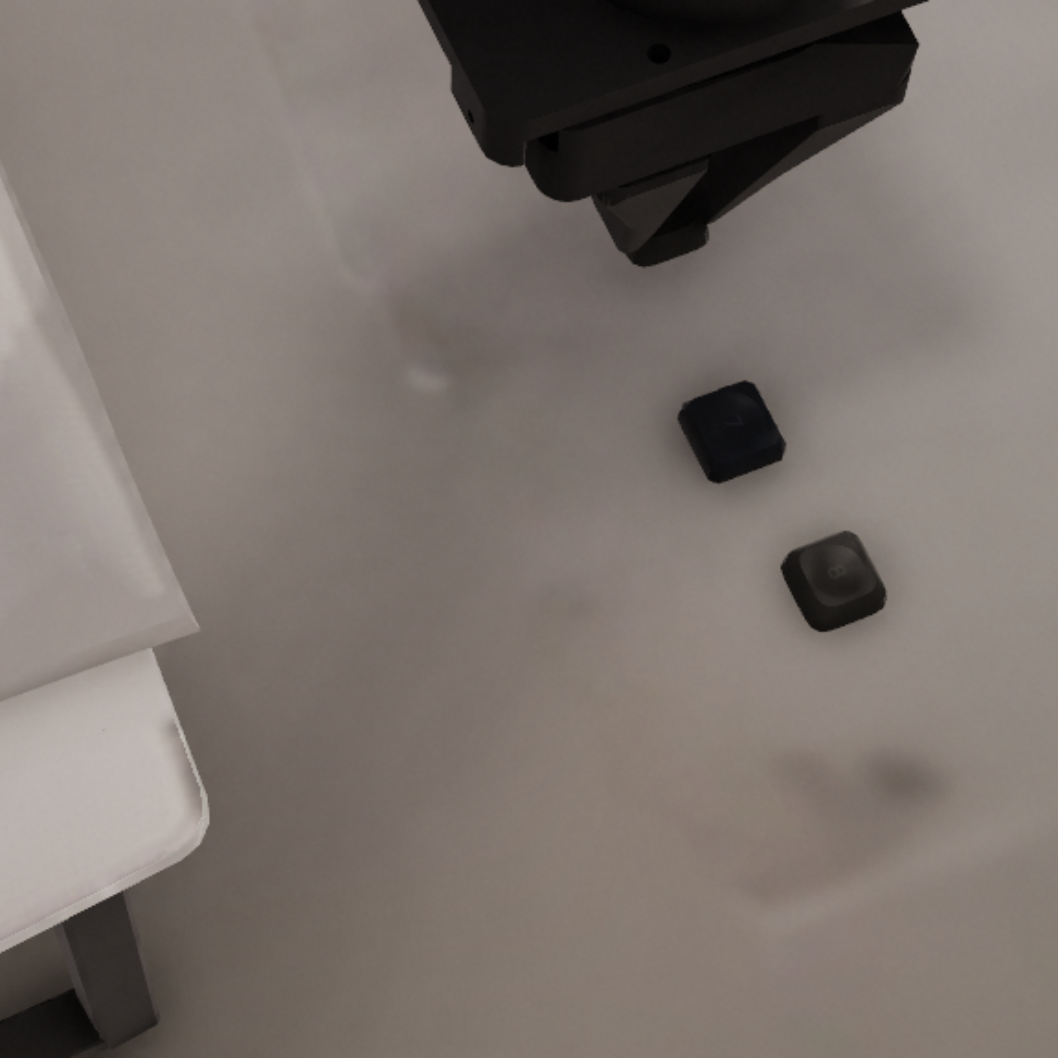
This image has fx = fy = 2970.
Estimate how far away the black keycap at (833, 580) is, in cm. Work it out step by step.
Real span ≈ 1.8 cm
Edges: (813, 540), (853, 620)
Span in pixels = √((853 − 813)² + (620 − 540)²) = 89 px
Distance from the camera = focal length × real span / span in pixels = 2970 × 1.8 / 89 = 60.1 cm
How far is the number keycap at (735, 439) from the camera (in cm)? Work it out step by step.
Real span ≈ 1.9 cm
Edges: (711, 391), (752, 471)
Span in pixels = √((752 − 711)² + (471 − 391)²) = 90 px
Distance from the camera = focal length × real span / span in pixels = 2970 × 1.9 / 90 = 62.7 cm
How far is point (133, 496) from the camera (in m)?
0.428
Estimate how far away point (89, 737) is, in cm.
42.1
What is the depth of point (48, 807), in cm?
41.8
